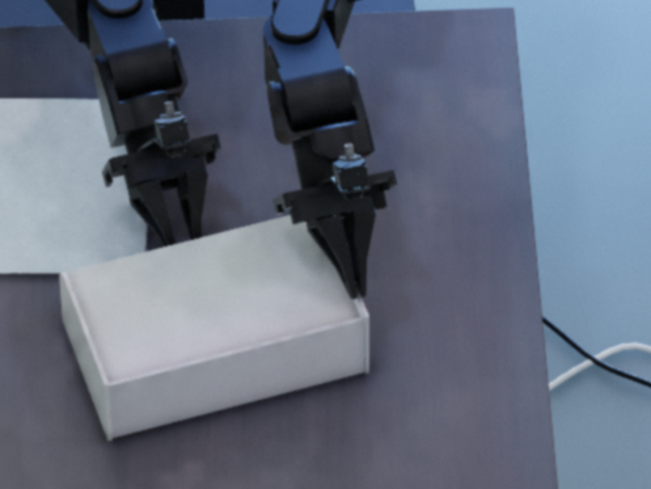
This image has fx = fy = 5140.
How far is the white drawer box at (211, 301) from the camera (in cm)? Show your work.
Actual size ≈ 15.6 cm
Edge pixels: (195, 238), (238, 404)
Size in pixels = √((238 - 195)² + (404 - 238)²) = 171 px
Depth = focal length × actual size / size in pixels = 5140 × 15.6 / 171 = 468.9 cm
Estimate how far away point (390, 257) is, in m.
4.642
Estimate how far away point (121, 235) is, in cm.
466.1
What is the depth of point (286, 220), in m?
4.581
